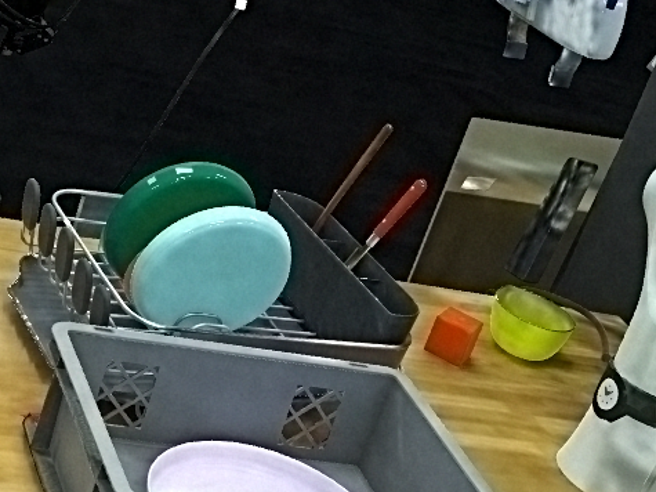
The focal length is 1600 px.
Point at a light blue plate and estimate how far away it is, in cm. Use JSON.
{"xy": [231, 278], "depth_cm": 175.0}
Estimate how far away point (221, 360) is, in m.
1.618
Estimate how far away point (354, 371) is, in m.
1.671
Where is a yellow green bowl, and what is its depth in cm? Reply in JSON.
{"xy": [532, 332], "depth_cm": 210.4}
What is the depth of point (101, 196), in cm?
189.4
